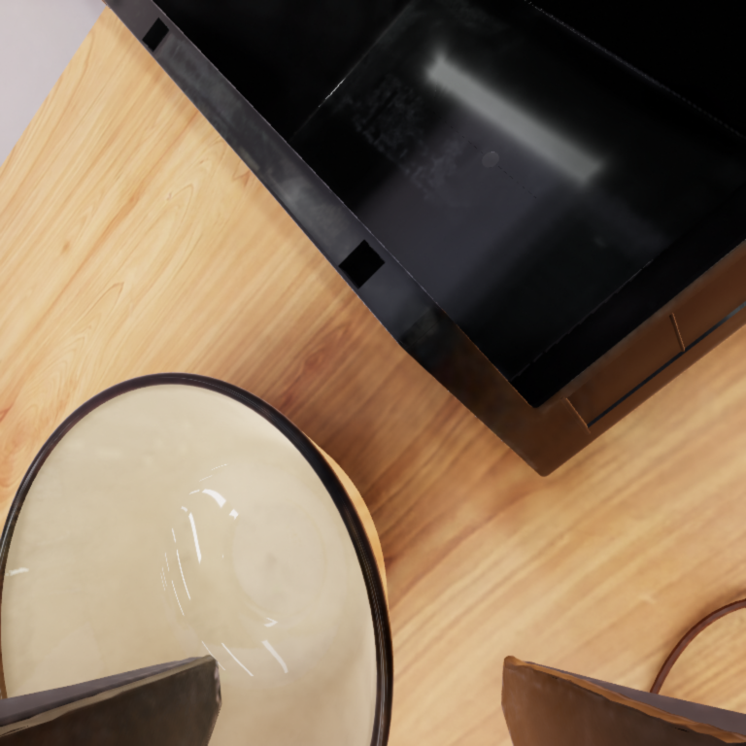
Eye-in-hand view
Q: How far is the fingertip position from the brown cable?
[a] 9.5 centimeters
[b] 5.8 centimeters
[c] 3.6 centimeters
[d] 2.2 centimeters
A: [a]
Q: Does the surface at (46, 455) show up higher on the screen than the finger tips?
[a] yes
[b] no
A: [a]
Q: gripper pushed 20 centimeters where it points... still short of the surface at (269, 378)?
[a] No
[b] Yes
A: [a]
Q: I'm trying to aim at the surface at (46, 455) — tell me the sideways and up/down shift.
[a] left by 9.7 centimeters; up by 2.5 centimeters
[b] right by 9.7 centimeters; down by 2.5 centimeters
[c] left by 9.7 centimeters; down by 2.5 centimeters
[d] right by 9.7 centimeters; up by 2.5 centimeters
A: [a]
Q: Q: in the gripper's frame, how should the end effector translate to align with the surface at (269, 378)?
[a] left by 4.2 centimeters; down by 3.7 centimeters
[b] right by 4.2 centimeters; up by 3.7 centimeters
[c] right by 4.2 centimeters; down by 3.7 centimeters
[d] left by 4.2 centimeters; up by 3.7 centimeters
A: [d]
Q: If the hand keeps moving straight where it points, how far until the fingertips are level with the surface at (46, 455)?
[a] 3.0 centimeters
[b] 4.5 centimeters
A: [b]
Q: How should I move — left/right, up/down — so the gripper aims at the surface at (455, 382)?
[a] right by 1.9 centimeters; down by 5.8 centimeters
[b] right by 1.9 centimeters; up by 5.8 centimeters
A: [b]
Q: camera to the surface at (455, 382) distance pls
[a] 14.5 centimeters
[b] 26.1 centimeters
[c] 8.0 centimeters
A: [c]
